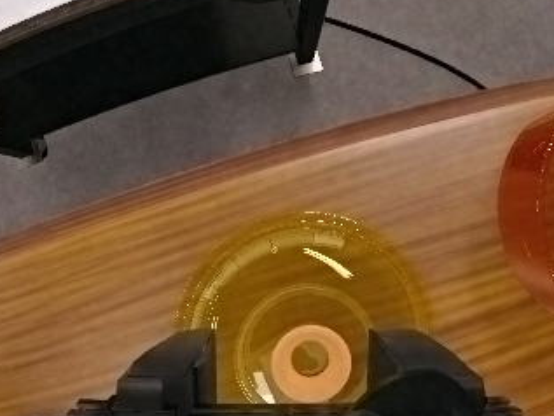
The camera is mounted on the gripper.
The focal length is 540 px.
<question>From this vantage point, how far off is the surface at (x=516, y=287)? Give it in inches.</question>
<answer>6.9 in.</answer>
<question>What is the distance between the camera and the surface at (x=477, y=247)? Give it in inches.</question>
<answer>6.9 in.</answer>
<question>I need to know if the surface at (x=20, y=247) is closer than 4.7 in to the camera. Reply YES or NO.</question>
<answer>NO.</answer>
<question>Checking: how far is the surface at (x=341, y=205) from my camera right now? Give it in inches.</question>
<answer>6.9 in.</answer>
<question>Depth estimate for the surface at (x=493, y=147), please. Give it in inches.</question>
<answer>6.9 in.</answer>
